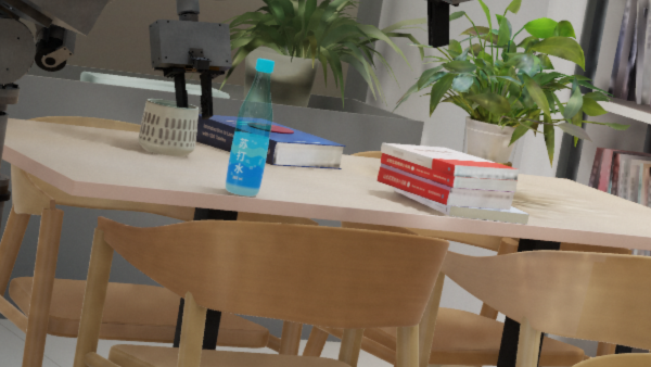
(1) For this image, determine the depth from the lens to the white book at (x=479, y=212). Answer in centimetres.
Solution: 442
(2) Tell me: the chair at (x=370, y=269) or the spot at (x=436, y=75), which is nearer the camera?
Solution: chair at (x=370, y=269)
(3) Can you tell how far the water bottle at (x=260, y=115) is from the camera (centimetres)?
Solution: 420
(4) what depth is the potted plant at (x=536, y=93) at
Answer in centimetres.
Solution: 457
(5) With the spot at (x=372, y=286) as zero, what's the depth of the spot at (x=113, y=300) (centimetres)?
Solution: 67
